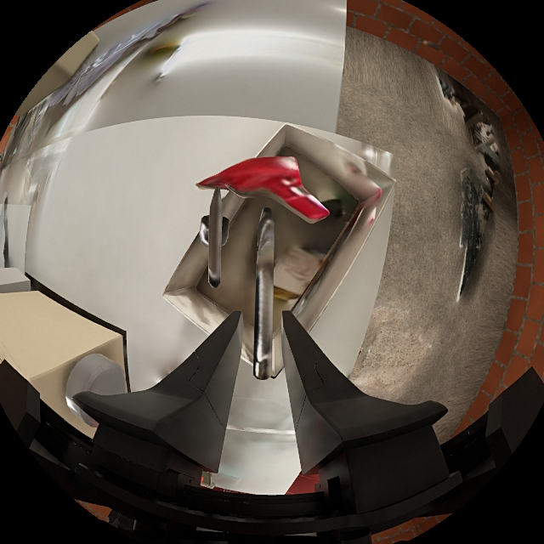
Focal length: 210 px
What move in the gripper's own frame would carry the fingertips to the surface at column 306, row 197? Measure in millimeters. Right: 21mm; up: 56mm; forward: 17mm
What move in the gripper's own frame would carry the fingertips to the surface at column 213, row 254? Measure in millimeters. Left: 22mm; up: 31mm; forward: 8mm
What move in the gripper's own frame would carry the fingertips to the surface at column 235, row 179? Measure in millimeters. Left: 13mm; up: 64mm; forward: 22mm
